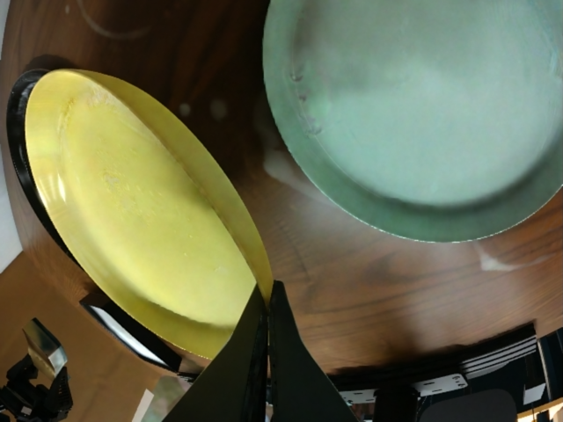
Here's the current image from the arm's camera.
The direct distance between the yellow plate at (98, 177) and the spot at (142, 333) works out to 50.6 cm.
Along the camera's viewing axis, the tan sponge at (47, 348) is 21.3 cm out.
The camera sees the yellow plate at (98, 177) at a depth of 11.6 cm.
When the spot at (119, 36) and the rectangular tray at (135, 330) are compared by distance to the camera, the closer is the spot at (119, 36).
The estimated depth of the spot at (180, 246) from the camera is 11.7 cm.
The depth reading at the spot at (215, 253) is 10.8 cm.
